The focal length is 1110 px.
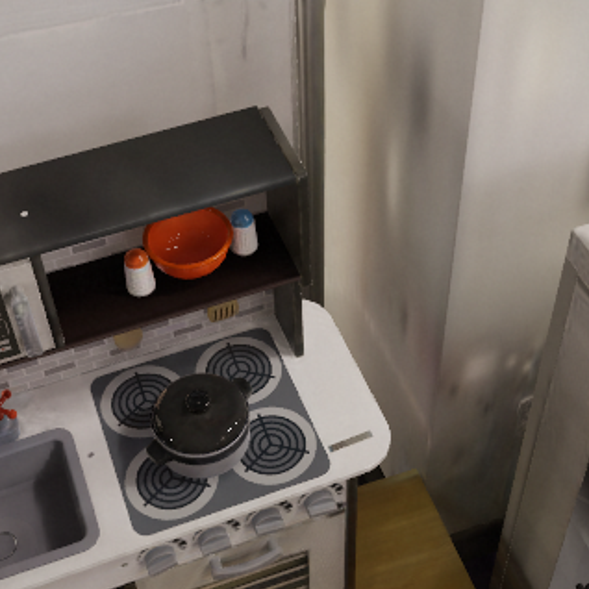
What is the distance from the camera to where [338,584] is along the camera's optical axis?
1.657 meters

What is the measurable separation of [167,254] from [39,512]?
38.9 cm

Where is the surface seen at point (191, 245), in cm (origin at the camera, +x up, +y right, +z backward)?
(6.1, -12.8, -138.6)

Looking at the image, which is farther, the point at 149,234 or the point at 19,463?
the point at 19,463

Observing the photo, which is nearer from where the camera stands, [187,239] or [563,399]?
[187,239]

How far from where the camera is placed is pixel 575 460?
1593mm

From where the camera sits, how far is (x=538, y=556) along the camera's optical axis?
6.042 ft

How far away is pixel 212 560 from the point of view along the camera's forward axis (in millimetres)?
1474

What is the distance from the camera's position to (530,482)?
5.833 feet

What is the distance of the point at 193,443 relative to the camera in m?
1.360

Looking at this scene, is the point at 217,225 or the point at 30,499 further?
the point at 30,499

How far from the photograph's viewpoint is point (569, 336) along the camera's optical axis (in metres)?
1.493

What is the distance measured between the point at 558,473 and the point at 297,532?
1.380 feet

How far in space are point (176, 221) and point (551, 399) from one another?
2.016 ft

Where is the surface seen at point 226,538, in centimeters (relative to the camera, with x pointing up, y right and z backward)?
(-30.6, -8.5, -141.8)

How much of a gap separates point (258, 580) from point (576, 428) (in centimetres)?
49.2

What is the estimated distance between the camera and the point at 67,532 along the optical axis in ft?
4.752

